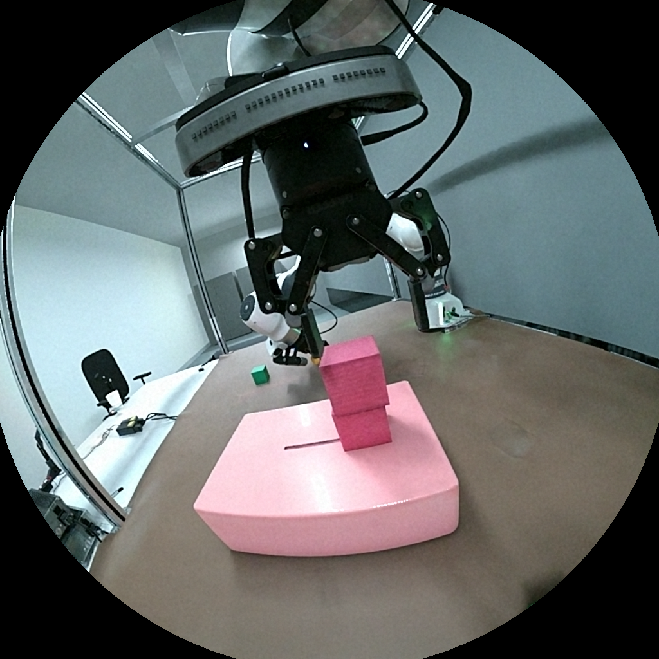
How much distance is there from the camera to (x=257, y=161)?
116.3 cm

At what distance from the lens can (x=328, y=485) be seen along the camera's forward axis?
213 millimetres

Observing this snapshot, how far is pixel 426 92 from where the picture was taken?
2.898 feet

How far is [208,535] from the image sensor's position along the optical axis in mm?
237

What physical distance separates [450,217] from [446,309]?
98.1cm

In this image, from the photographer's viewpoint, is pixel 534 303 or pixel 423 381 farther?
pixel 534 303

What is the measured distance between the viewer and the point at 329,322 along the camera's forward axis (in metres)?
1.426

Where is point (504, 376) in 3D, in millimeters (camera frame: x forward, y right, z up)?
(426, 396, -106)

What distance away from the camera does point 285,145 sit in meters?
0.117

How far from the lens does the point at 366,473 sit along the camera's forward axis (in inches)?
8.50

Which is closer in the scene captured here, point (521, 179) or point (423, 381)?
point (423, 381)

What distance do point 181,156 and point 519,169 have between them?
4.436 feet

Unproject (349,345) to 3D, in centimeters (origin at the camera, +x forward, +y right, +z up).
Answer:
(25.9, 2.2, -1.8)

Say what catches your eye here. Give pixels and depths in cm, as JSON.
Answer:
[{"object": "pink cube", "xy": [339, 370], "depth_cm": 22.4}, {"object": "pink box", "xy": [348, 508], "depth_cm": 17.8}]

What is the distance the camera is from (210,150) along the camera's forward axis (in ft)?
0.242

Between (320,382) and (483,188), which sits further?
(483,188)

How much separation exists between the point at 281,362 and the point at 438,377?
444mm

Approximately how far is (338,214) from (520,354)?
603 mm
